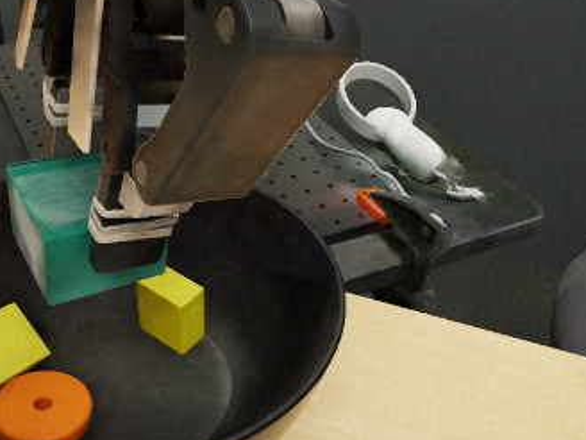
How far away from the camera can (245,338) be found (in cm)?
30.4

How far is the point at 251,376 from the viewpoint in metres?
0.29

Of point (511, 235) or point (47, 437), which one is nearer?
point (47, 437)

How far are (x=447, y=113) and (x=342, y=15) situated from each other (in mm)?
1888

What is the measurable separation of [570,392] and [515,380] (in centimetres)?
2.7

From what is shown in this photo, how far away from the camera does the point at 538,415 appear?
299 millimetres

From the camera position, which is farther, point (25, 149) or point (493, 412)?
point (25, 149)

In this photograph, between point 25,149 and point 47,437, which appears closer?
point 47,437

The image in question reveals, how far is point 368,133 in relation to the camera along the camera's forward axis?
2.307ft

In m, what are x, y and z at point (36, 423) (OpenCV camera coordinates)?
(-0.098, 0.078, 0.244)

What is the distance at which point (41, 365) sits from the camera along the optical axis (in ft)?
0.92

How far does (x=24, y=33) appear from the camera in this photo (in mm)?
176

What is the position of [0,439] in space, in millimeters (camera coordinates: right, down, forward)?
(-110, 83, 240)

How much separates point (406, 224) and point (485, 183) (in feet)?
0.56

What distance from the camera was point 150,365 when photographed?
0.29 metres

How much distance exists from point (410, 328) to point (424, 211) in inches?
8.33

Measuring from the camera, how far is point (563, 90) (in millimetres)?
1814
